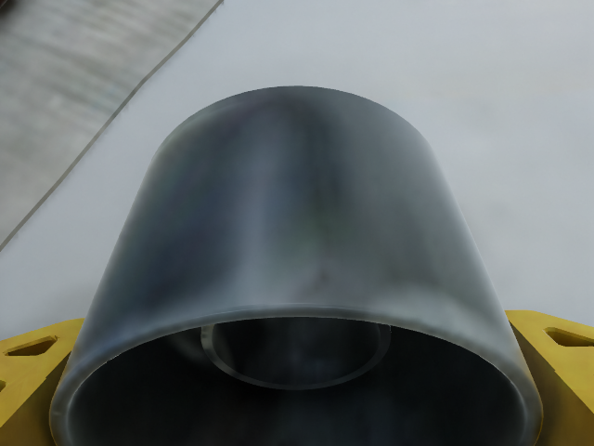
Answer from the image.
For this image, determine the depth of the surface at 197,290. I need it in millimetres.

Relative to the camera, the surface at 197,290 sits at a depth of 60 mm.

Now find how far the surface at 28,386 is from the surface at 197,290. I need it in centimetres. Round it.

Measured point to point, the surface at 197,290 and the surface at 28,386 are 3 cm apart.

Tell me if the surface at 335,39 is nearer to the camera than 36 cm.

yep

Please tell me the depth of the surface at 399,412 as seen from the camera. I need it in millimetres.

The range from the camera to the surface at 399,412 is 103 mm.

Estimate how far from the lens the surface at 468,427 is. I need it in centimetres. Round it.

Relative to the camera, the surface at 468,427 sits at a depth of 9 cm.

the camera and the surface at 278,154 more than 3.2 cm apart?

yep

